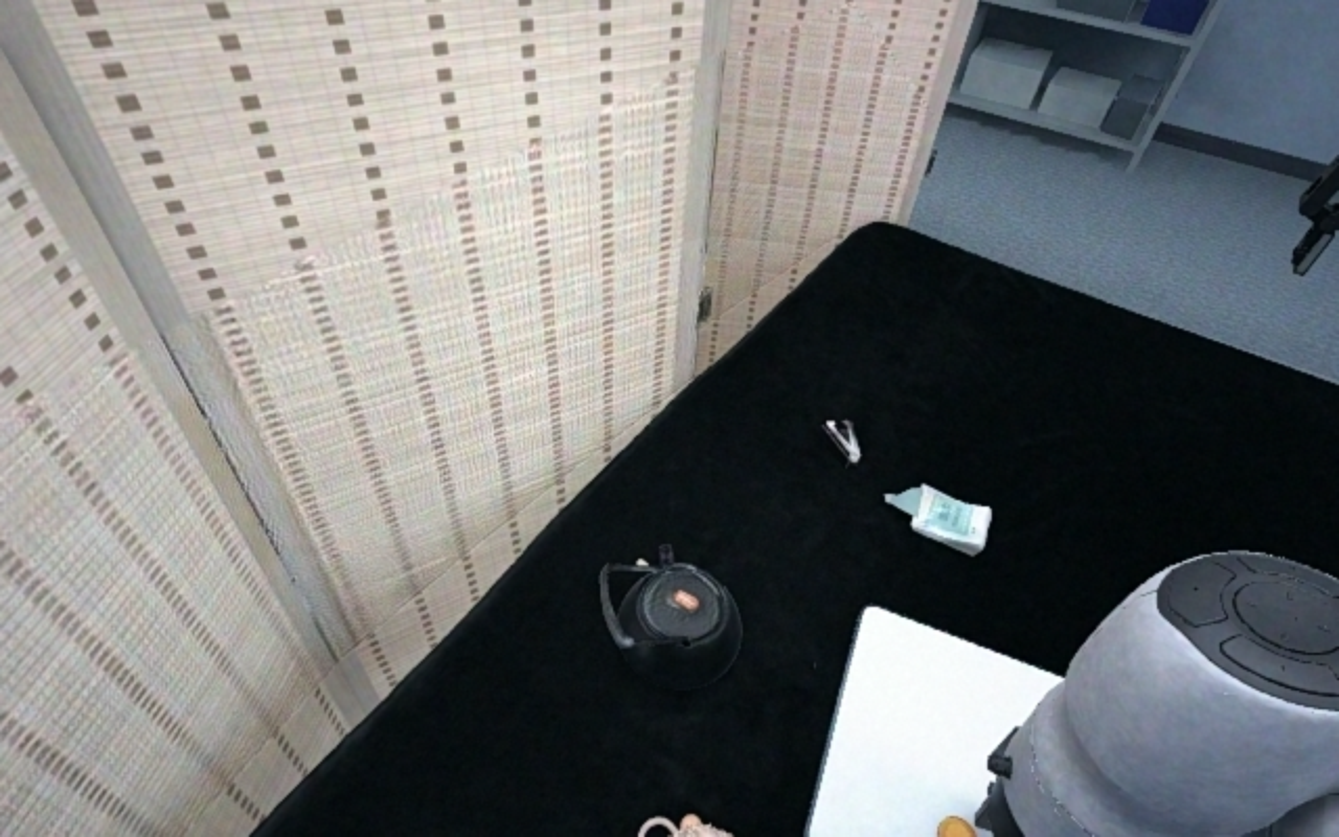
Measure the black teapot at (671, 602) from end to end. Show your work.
Actual size ≈ 6.7 cm
Edge pixels: (642, 600), (721, 608)
Apparent size = sqrt((721 - 642)^2 + (608 - 600)^2) = 79 px
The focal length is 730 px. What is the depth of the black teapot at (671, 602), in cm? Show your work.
Depth = focal length * actual size / apparent size = 730 * 6.7 / 79 = 61.9 cm
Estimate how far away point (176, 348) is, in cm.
55.3
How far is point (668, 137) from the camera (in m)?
0.661
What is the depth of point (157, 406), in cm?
54.5
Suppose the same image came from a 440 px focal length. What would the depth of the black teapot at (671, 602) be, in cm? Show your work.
Depth = focal length * actual size / apparent size = 440 * 6.7 / 79 = 37.3 cm
